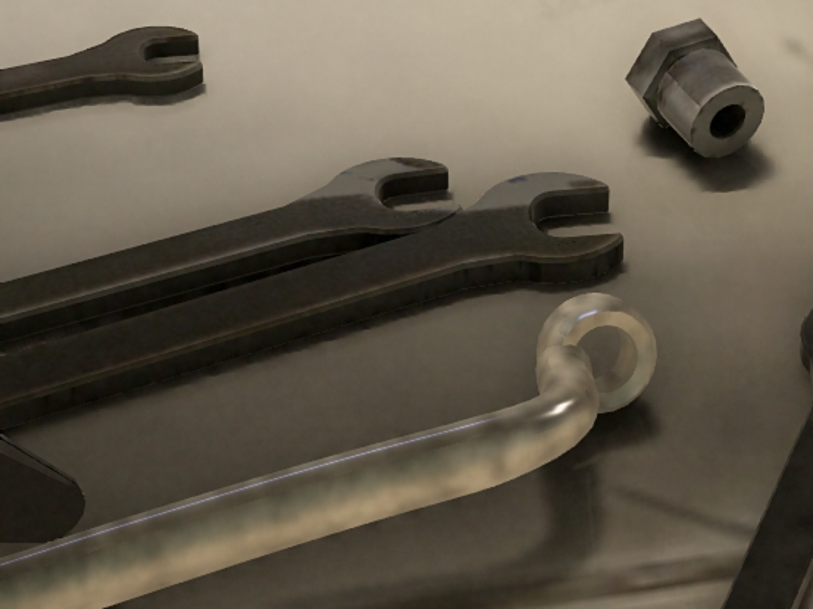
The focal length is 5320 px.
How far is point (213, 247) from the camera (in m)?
0.73
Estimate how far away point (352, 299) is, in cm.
71.7
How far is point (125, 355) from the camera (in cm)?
70.5
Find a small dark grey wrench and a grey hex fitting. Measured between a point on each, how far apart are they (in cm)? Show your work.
Small dark grey wrench: at (119, 58), depth ≈ 76.7 cm
Grey hex fitting: at (713, 96), depth ≈ 74.7 cm
Difference in the image plane ≈ 8.6 cm
Depth difference = 76.7 − 74.7 = 2.0 cm
Distance = √(difference in the image plane² + depth difference²) = √(8.6² + 2.0²) = 8.8 cm
